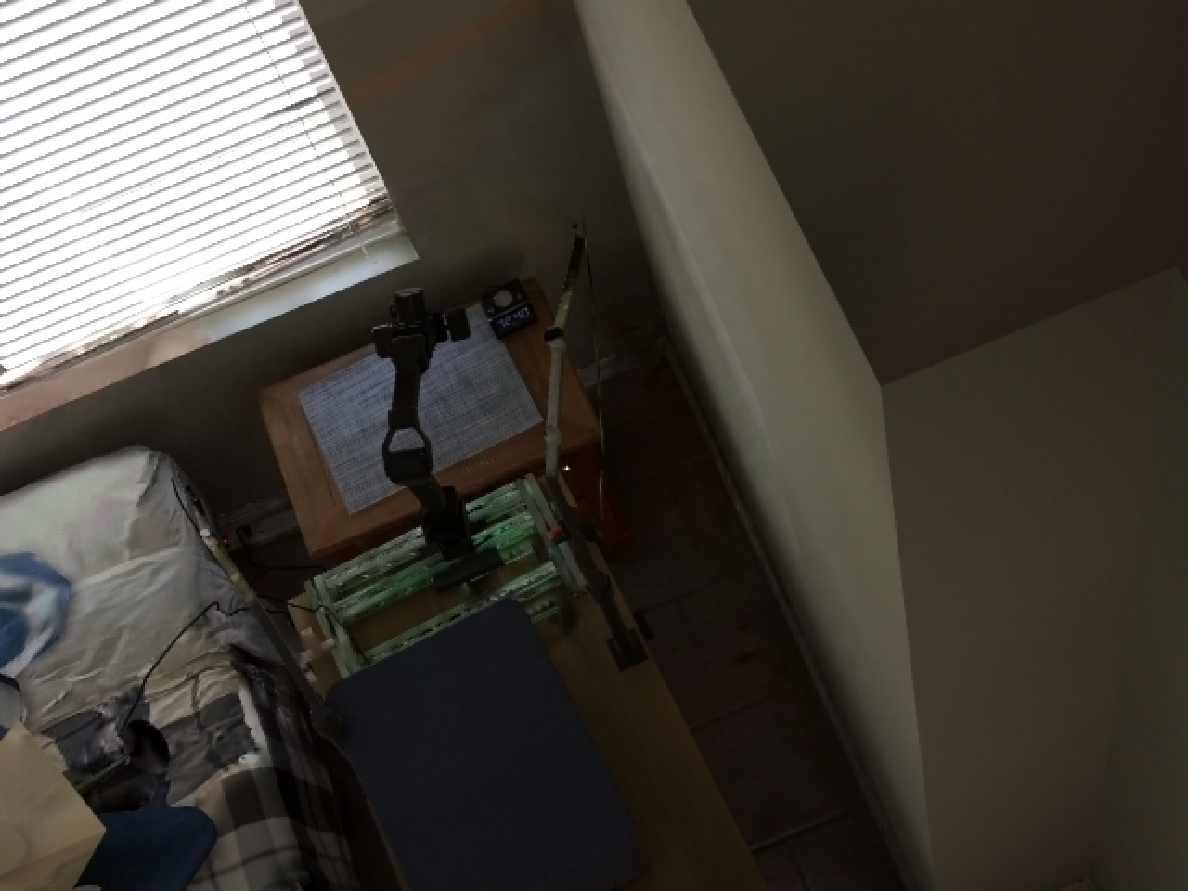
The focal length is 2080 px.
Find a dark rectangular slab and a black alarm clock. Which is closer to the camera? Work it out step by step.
Dark rectangular slab: pixel (466, 745), depth ≈ 360.5 cm
Black alarm clock: pixel (513, 314), depth ≈ 436.2 cm
Comparison: 360.5 < 436.2
Closer to the camera: dark rectangular slab
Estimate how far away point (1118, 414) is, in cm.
240.0
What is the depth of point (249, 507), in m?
4.988
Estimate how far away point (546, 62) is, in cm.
400.9
